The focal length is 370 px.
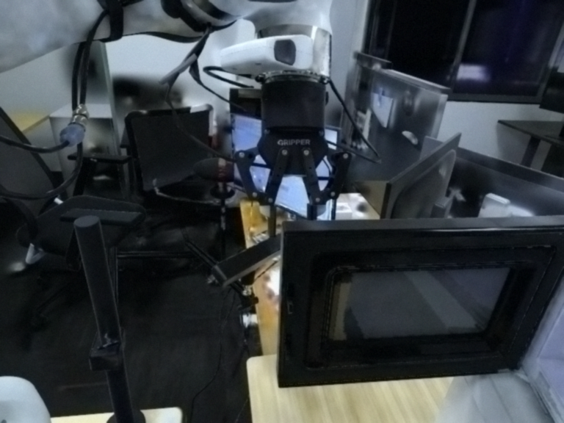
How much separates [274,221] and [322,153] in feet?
0.32

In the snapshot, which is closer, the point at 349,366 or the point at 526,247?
the point at 526,247

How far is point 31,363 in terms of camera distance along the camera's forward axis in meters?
1.78

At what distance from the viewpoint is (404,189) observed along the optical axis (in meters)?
0.85

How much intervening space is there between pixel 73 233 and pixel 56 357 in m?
0.74

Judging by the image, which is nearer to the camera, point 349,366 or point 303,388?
point 349,366

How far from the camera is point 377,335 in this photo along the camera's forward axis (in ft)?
1.62

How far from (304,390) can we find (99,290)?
1.689ft

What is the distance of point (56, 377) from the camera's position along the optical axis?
67.84 inches

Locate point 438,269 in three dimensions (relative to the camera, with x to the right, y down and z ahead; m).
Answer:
(0.191, 0.071, 0.452)

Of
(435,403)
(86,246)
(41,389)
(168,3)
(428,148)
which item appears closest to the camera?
(168,3)

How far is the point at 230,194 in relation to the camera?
7.090ft

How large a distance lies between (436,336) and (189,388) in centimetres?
151.7

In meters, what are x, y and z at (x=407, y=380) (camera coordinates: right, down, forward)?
(0.302, 0.408, 0.889)

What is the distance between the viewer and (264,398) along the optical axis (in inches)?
32.43

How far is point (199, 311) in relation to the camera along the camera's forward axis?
215.3cm

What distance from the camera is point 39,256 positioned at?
185.4cm
